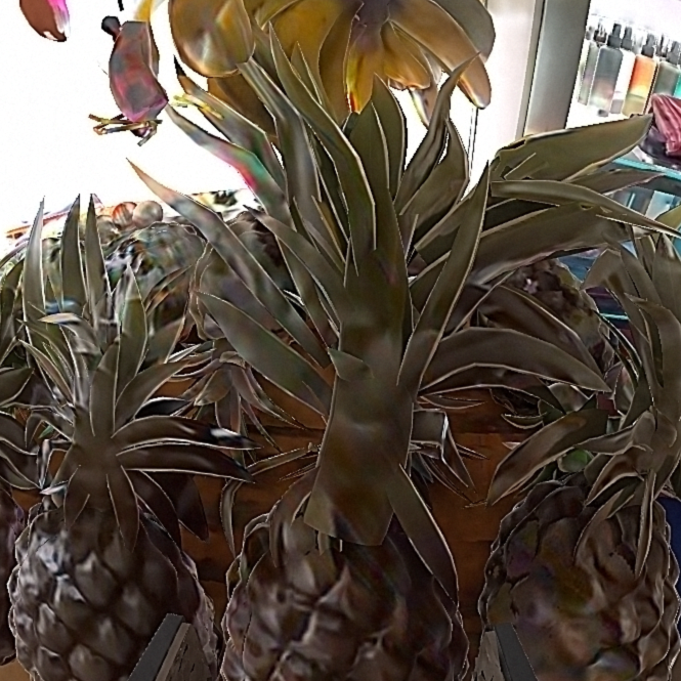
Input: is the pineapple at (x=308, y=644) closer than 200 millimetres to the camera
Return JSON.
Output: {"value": true}
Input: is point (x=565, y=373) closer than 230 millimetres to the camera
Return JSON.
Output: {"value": true}
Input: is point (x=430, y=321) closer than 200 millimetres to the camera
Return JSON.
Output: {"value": true}
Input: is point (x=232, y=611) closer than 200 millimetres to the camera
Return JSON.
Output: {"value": true}
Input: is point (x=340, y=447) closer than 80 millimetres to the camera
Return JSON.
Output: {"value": false}
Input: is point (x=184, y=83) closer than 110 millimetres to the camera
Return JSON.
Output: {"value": false}
